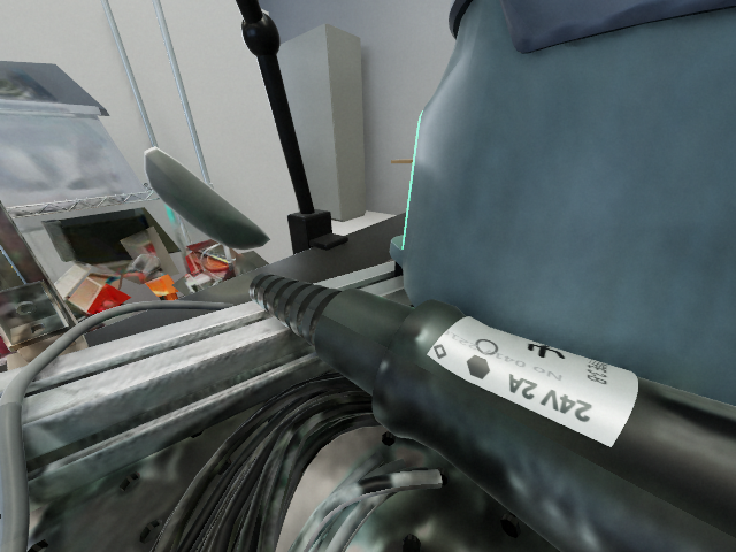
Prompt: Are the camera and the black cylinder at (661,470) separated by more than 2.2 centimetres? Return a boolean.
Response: true

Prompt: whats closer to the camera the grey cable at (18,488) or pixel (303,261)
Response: the grey cable at (18,488)

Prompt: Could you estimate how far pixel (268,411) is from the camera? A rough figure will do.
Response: roughly 11 centimetres

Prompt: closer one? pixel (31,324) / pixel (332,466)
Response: pixel (332,466)

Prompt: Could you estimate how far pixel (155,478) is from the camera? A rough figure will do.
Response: roughly 10 centimetres

